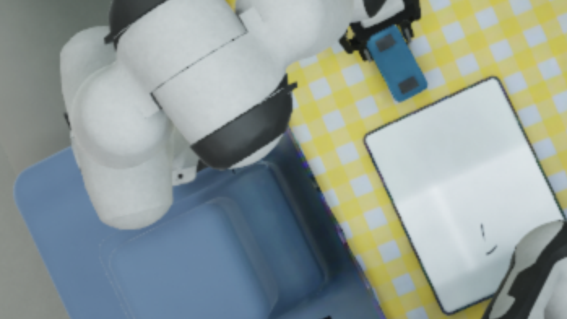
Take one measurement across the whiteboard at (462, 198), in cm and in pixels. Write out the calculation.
Physical size ≈ 23.1 cm
Edges: (403, 227), (540, 162)
Size in the image = √((540 − 403)² + (227 − 162)²) = 152 px
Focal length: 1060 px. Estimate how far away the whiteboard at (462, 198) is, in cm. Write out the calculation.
Depth = focal length × physical size ÷ size in the image = 1060 × 23.1 ÷ 152 = 161.1 cm
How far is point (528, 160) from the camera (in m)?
1.616
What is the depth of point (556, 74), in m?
1.621
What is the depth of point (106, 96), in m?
1.038
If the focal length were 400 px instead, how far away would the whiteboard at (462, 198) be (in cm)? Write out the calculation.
Depth = focal length × physical size ÷ size in the image = 400 × 23.1 ÷ 152 = 60.8 cm
